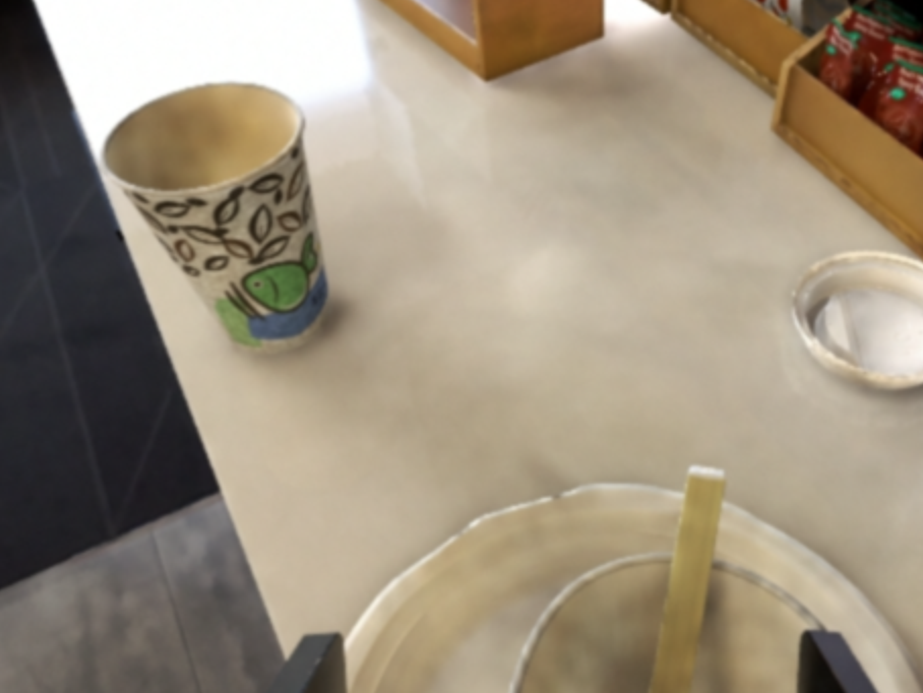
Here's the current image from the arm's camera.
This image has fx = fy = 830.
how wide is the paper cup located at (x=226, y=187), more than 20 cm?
No
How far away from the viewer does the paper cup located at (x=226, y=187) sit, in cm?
34.6 cm
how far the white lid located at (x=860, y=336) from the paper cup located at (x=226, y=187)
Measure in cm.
31.6 cm
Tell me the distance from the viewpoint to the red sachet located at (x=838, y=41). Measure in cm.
49.3 cm
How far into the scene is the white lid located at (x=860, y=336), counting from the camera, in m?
0.438 m
